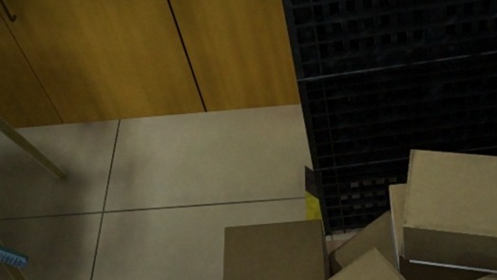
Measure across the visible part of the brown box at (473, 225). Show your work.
Actual span ≈ 11.2 cm
Endpoints: (470, 269), (480, 155)
Apparent span = √((480 − 470)² + (269 − 155)²) = 114 px
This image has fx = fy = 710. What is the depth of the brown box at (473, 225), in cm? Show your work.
Depth = focal length × actual span ÷ apparent span = 710 × 11.2 ÷ 114 = 69.8 cm
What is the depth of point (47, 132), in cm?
210.1
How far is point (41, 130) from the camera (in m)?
2.114
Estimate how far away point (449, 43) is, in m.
1.252
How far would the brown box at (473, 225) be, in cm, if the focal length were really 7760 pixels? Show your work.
Depth = focal length × actual span ÷ apparent span = 7760 × 11.2 ÷ 114 = 762.4 cm
